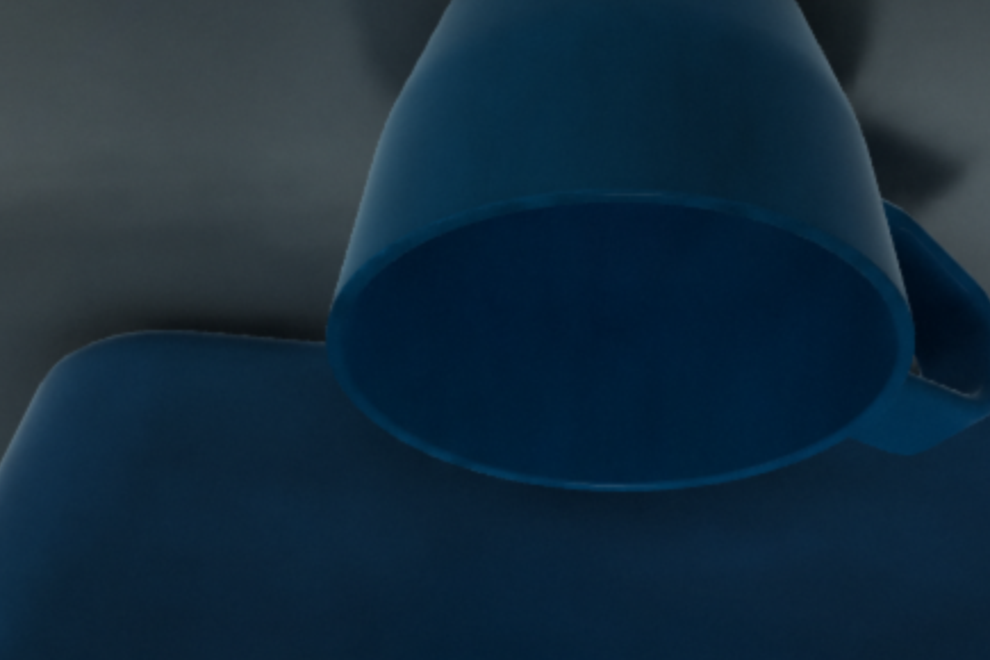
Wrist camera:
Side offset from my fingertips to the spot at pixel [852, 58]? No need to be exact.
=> right: 2cm
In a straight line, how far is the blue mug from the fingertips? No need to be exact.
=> roughly 6cm
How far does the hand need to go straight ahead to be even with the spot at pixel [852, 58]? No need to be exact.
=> roughly 7cm
